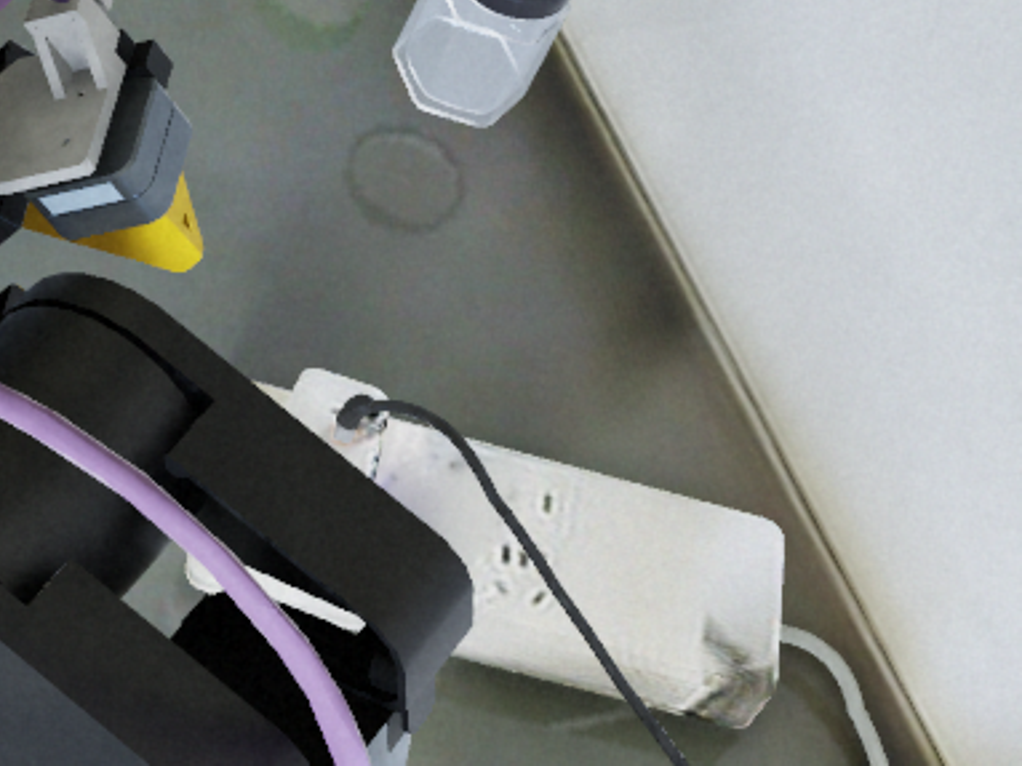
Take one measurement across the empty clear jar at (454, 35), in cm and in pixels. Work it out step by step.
Physical span ≈ 5.4 cm
Opposite edges: (410, 15), (536, 74)
Apparent span = √((536 − 410)² + (74 − 15)²) = 139 px
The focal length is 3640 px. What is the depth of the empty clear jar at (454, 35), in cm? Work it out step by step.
Distance = focal length × physical span ÷ apparent span = 3640 × 5.4 ÷ 139 = 141.4 cm
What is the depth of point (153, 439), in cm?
79.0
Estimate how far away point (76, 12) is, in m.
1.095
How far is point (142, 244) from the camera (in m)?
1.211
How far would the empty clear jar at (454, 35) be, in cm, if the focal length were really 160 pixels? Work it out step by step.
Distance = focal length × physical span ÷ apparent span = 160 × 5.4 ÷ 139 = 6.2 cm
